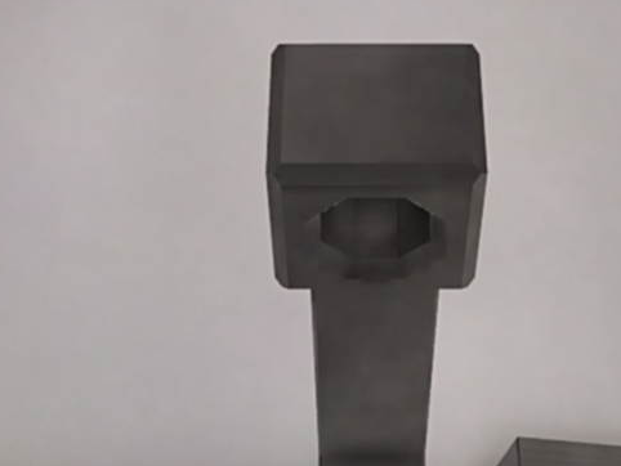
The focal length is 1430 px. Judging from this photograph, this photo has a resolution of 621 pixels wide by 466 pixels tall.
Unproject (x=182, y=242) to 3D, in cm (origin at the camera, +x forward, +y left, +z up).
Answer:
(25.8, 2.3, -0.2)

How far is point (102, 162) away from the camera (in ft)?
0.868

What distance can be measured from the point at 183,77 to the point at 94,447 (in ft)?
0.263

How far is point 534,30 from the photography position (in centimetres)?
30.4

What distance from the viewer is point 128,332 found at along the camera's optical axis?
0.808ft

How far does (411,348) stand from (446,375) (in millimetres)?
150

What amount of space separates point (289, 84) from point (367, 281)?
15mm

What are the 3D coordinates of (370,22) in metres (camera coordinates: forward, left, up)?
(0.296, -0.012, 0.044)

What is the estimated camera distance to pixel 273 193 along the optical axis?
0.091m

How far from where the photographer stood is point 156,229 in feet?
0.849

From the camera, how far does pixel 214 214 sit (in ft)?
0.863

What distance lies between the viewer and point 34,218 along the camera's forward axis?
0.255 metres

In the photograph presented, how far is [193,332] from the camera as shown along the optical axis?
0.249 meters
